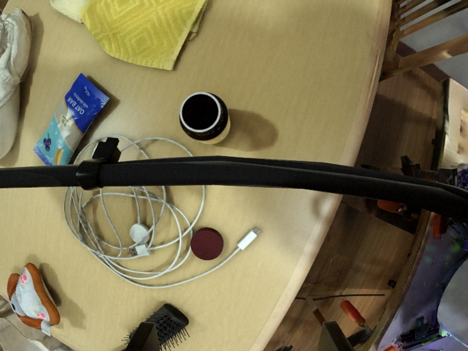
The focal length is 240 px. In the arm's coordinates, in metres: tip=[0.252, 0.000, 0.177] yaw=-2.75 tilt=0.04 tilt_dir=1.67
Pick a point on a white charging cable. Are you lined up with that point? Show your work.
White charging cable: pixel (156, 221)
Spot straight below the gripper: (237, 233)
Gap right in the image ~ -0.097 m
Gap up in the image ~ 0.017 m
Image right, in the arm's axes = (cos(yaw), sin(yaw)) = (cos(-2.75), sin(-2.75)) = (-0.924, -0.382)
Image up, in the arm's axes = (-sin(yaw), cos(yaw)) = (0.382, -0.924)
Move = gap right * image right + gap up * image up = -0.097 * (-0.924, -0.382) + 0.017 * (0.382, -0.924) = (0.096, 0.021) m
New position = tip + move = (0.252, 0.000) + (0.096, 0.021) = (0.348, 0.021) m
Length of the move = sqrt(0.096**2 + 0.021**2) = 0.098 m
Lined up (within 0.02 m)? 0.098 >= 0.02, so no
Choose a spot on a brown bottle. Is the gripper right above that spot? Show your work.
Brown bottle: pixel (198, 109)
Spot straight below the gripper: (237, 233)
Gap right in the image ~ -0.044 m
Gap up in the image ~ 0.149 m
Image right, in the arm's axes = (cos(yaw), sin(yaw)) = (cos(-2.75), sin(-2.75)) = (-0.924, -0.382)
Image up, in the arm's axes = (-sin(yaw), cos(yaw)) = (0.382, -0.924)
Move = gap right * image right + gap up * image up = -0.044 * (-0.924, -0.382) + 0.149 * (0.382, -0.924) = (0.098, -0.121) m
New position = tip + move = (0.252, 0.000) + (0.098, -0.121) = (0.350, -0.121) m
Length of the move = sqrt(0.098**2 + (-0.121)**2) = 0.156 m
Lined up (within 0.02 m)? 0.156 >= 0.02, so no
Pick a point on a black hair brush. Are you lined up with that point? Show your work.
Black hair brush: pixel (165, 327)
Spot straight below the gripper: (237, 233)
Gap right in the image ~ -0.099 m
Gap up in the image ~ -0.138 m
Image right, in the arm's axes = (cos(yaw), sin(yaw)) = (cos(-2.75), sin(-2.75)) = (-0.924, -0.382)
Image up, in the arm's axes = (-sin(yaw), cos(yaw)) = (0.382, -0.924)
Move = gap right * image right + gap up * image up = -0.099 * (-0.924, -0.382) + (-0.138) * (0.382, -0.924) = (0.039, 0.165) m
New position = tip + move = (0.252, 0.000) + (0.039, 0.165) = (0.291, 0.165) m
Length of the move = sqrt(0.039**2 + 0.165**2) = 0.170 m
Lined up (within 0.02 m)? 0.170 >= 0.02, so no
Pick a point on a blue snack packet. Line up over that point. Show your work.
Blue snack packet: pixel (62, 126)
Spot straight below the gripper: (237, 233)
Gap right in the image ~ -0.234 m
Gap up in the image ~ 0.139 m
Image right, in the arm's axes = (cos(yaw), sin(yaw)) = (cos(-2.75), sin(-2.75)) = (-0.924, -0.382)
Image up, in the arm's axes = (-sin(yaw), cos(yaw)) = (0.382, -0.924)
Move = gap right * image right + gap up * image up = -0.234 * (-0.924, -0.382) + 0.139 * (0.382, -0.924) = (0.269, -0.039) m
New position = tip + move = (0.252, 0.000) + (0.269, -0.039) = (0.521, -0.039) m
Length of the move = sqrt(0.269**2 + (-0.039)**2) = 0.272 m
Already lined up (within 0.02 m)? 0.272 >= 0.02, so no
